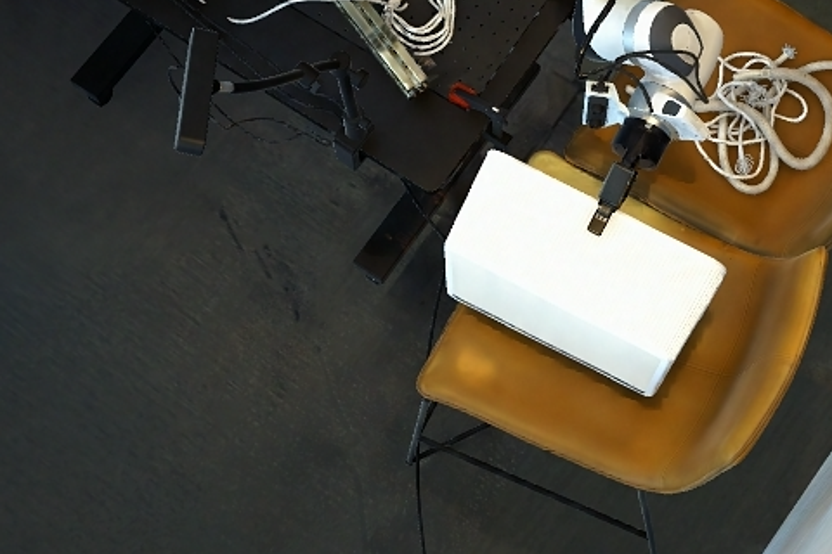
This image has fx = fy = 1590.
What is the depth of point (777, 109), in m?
2.66
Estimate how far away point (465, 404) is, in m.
2.44
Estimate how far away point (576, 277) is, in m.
2.22
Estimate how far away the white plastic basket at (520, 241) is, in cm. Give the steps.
Actual size: about 36.7 cm
Opposite edges: (458, 214), (691, 333)
Size in the image = sqrt((691 - 458)^2 + (333 - 214)^2) = 262 px
Distance = focal length * actual size / size in the image = 1590 * 36.7 / 262 = 222.7 cm
